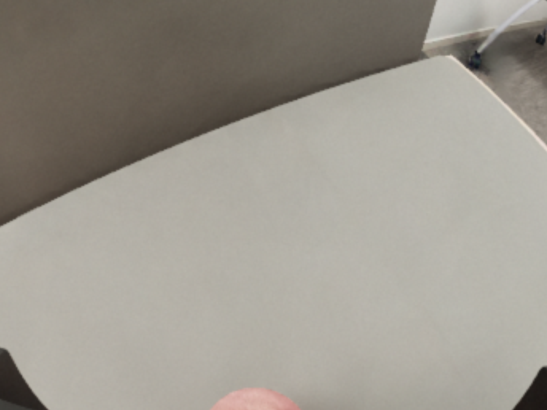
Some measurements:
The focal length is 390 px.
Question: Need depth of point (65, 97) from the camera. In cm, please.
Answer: approximately 28.7 cm

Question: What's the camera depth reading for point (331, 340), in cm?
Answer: approximately 25.3 cm

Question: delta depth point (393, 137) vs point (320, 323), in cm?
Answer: approximately 9.0 cm

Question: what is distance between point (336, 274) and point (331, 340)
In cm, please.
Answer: approximately 5.1 cm

